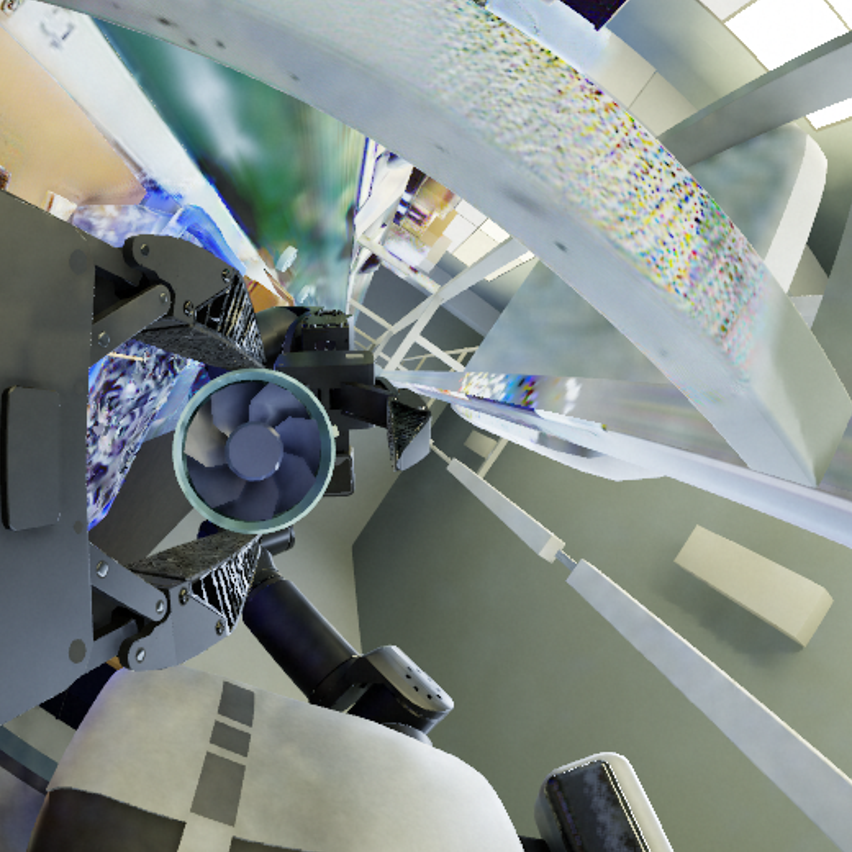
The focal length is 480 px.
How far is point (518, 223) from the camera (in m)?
0.13
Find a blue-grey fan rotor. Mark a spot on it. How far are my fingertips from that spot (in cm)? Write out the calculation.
Where the fingertips would meet: at (259, 451), depth: about 19.9 cm
Blue-grey fan rotor: at (244, 435), depth: about 18.2 cm
Forward = object depth - fingertip depth = 18.2 - 19.9 = -1.7 cm
Right of the fingertips: about 0.0 cm
Down from the fingertips: about -0.6 cm
Distance = sqrt(forward^2 + right^2 + down^2) = sqrt((-1.7)^2 + 0.0^2 + (-0.6)^2) = 1.8 cm
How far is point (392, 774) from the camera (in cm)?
28.8
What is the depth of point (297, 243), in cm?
110.8
